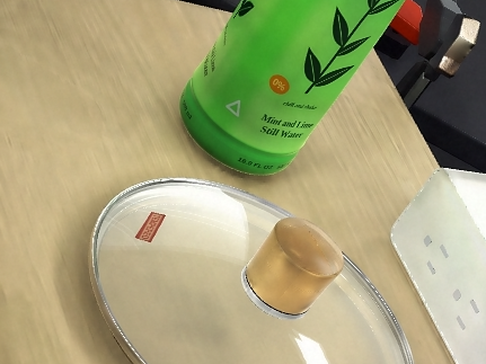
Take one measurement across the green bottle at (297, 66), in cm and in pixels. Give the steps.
Actual size ~ 6.6 cm
Opposite edges: (229, 19), (338, 95)
Size in the image = sqrt((338 - 229)**2 + (95 - 19)**2) = 133 px
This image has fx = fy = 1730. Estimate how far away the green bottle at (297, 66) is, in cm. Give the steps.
Depth = focal length * actual size / size in the image = 1730 * 6.6 / 133 = 85.8 cm
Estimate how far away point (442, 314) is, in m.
0.875
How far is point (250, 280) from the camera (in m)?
0.767
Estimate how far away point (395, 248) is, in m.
0.908
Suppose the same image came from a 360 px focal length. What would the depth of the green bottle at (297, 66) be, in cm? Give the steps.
Depth = focal length * actual size / size in the image = 360 * 6.6 / 133 = 17.9 cm
